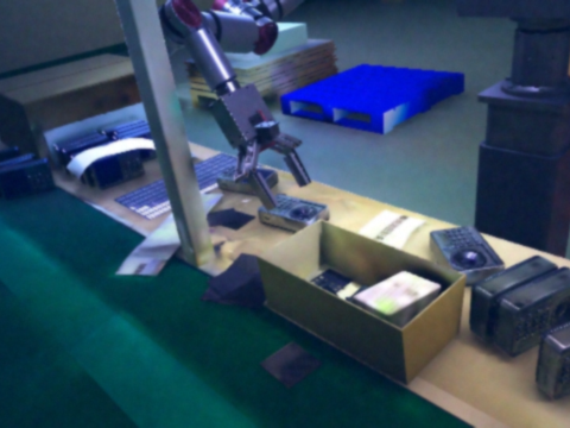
What's the depth of the radio located at (x=518, y=333) in this frame? Use millimeters.
about 567 millimetres
Distance from camera to the open cardboard box located at (x=328, y=240): does it exceed 600 millimetres?
yes
Distance of the open cardboard box located at (x=328, y=240) relative to the point at (x=507, y=282)? Use millimeters.
about 250 millimetres
closer one? the point at (x=550, y=421) / the point at (x=154, y=289)
the point at (x=550, y=421)
Compute the depth of the point at (x=379, y=291) in camera coordinates. Use millimeters.
about 581 millimetres
Has the point at (x=181, y=282) got more than 2000 millimetres of space between it and the camera?
no
Tell me the distance from the viewpoint to the point at (x=388, y=308). Use millimeters.
about 560 millimetres
